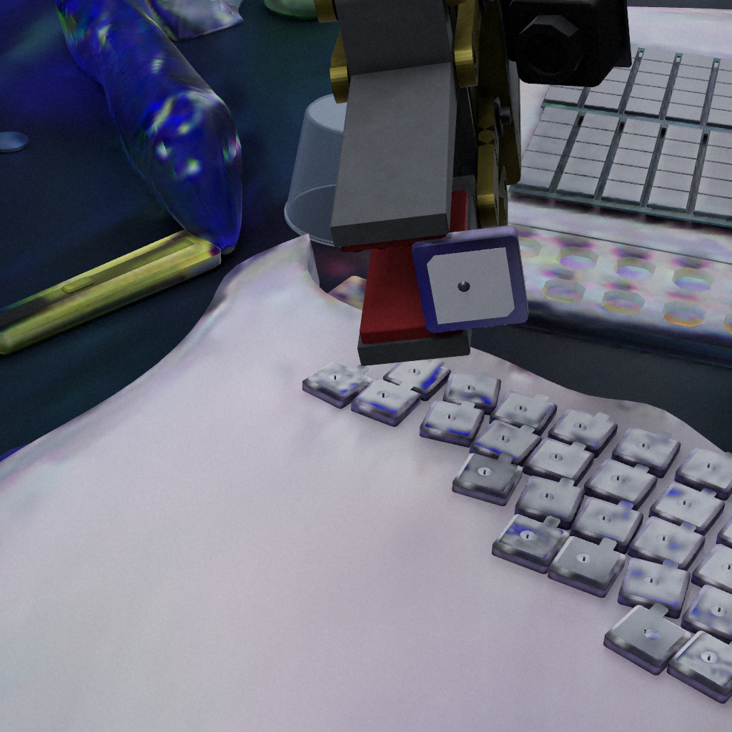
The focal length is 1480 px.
Input: what is distance of the surface at (143, 582) to the camera
No need to be exact.
Output: Looks like 50 cm.
Input: Does the surface at (723, 431) sit beyond the 30 cm mark from the camera?
Output: yes
Input: how far is it the grey square tile at (465, 486) to the white rectangular tray at (565, 218)
No need to be exact.
Output: ~28 cm
Input: What's the depth of the white rectangular tray at (565, 218) in this frame? No need to be exact.
Output: I'd estimate 79 cm.
Input: How much further from the camera does the surface at (279, 239) appear to be than the grey square tile at (465, 486)? No need to be exact.
Output: It's 23 cm deeper.
Input: What's the range from the camera to the surface at (384, 509)? No need to be exact.
Output: That's 53 cm.
